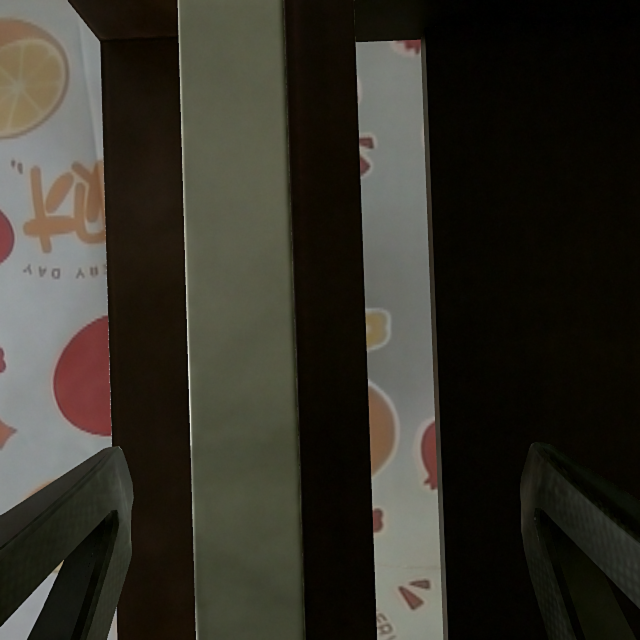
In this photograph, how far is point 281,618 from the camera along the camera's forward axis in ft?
0.276

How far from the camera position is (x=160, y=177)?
27.3cm

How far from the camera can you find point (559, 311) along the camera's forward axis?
0.269 m

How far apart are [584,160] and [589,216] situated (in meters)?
0.032

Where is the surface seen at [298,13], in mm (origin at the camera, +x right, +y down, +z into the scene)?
(-4, -56, 86)

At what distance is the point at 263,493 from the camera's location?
0.278ft

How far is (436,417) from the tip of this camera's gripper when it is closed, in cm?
19.6

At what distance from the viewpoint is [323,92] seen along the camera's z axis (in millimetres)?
86

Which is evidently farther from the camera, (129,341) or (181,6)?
(129,341)

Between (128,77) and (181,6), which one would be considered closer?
(181,6)

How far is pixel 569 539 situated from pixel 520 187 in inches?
9.02

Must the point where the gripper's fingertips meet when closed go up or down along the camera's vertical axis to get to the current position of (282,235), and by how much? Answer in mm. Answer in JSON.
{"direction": "up", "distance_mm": 47}

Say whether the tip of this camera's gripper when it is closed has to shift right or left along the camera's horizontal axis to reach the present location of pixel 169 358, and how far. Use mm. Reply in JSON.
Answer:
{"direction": "left", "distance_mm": 87}

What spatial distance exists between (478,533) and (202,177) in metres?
0.260

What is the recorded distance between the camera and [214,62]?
8.6 cm

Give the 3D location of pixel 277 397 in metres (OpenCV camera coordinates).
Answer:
(-0.008, 0.014, 0.085)

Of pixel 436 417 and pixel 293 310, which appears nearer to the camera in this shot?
pixel 293 310

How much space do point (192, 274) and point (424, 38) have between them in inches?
10.20

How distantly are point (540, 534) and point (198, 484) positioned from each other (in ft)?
0.208

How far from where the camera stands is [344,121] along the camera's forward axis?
0.086 meters

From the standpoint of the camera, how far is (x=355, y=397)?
0.279 feet

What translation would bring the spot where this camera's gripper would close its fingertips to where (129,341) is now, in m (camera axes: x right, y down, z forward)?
(-0.111, -0.019, 0.176)

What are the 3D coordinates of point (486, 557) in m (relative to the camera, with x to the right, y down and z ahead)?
(0.095, 0.136, 0.268)

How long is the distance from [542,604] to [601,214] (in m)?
0.248

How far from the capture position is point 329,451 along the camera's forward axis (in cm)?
8.5
